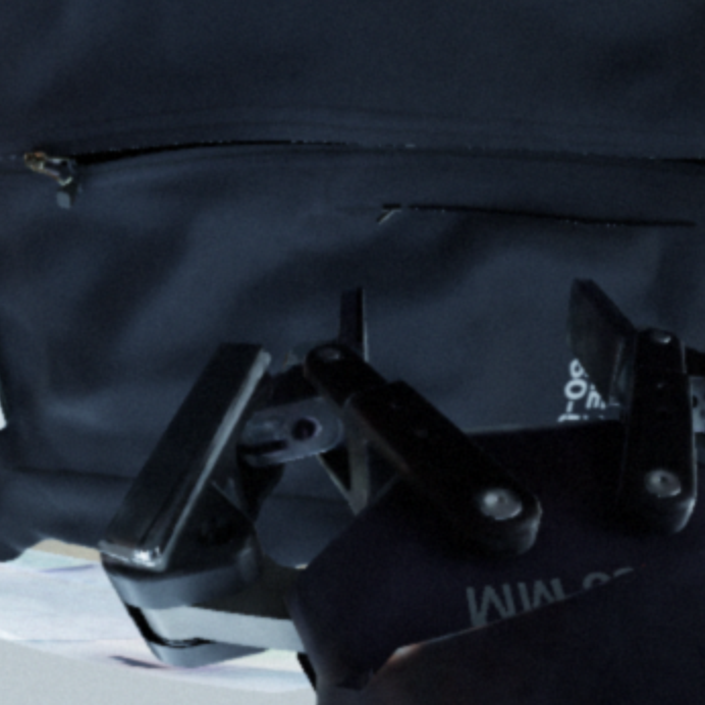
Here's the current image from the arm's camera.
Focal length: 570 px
[request] I'd like the distance from the camera to the surface at (259, 414).
(A) 115mm
(B) 211mm
(C) 63mm
(D) 34mm
[reply] (A)
[request] Who's closer to the camera, the surface at (579, 382) or the surface at (687, 115)?
(A) the surface at (579, 382)
(B) the surface at (687, 115)
[reply] (B)
[request] Please tell me the depth of the surface at (223, 636) as seen from the camera.
(A) 78mm
(B) 159mm
[reply] (A)
[request] How far from the camera would you say the surface at (602, 115) is?
(A) 65mm
(B) 94mm
(C) 134mm
(D) 193mm
[reply] (D)
